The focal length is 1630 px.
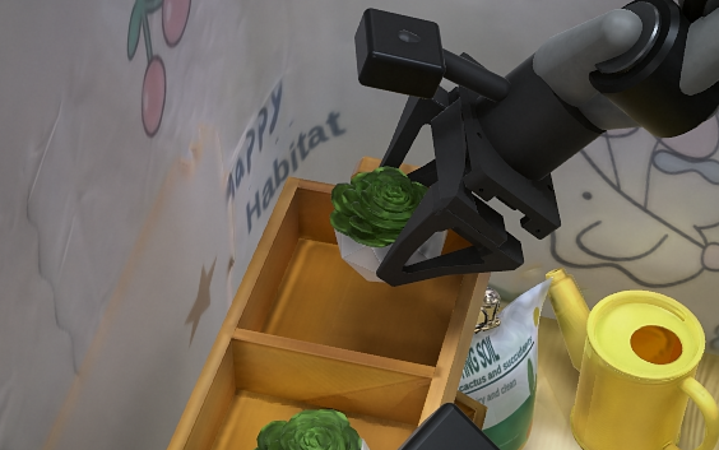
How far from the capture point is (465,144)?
857 millimetres

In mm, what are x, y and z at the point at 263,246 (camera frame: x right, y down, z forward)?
(-57, 13, 970)

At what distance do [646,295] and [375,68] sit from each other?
576mm

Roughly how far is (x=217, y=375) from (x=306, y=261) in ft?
0.475

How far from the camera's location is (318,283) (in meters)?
1.010

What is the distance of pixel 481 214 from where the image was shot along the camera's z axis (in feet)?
2.828

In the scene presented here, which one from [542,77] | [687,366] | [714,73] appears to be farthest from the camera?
[687,366]

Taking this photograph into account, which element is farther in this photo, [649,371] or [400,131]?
[649,371]

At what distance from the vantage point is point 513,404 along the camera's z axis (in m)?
1.285

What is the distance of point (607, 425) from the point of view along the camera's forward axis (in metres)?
1.325

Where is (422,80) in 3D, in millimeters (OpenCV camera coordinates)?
(32, -74, 832)

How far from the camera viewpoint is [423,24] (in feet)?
2.791

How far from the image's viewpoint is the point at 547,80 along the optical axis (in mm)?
846

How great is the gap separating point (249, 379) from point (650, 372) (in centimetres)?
45.5

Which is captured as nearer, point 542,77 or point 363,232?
point 542,77

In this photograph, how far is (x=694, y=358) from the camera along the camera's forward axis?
1286 millimetres

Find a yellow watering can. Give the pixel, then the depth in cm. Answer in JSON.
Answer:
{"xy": [618, 367], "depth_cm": 127.6}

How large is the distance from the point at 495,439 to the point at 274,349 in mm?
425
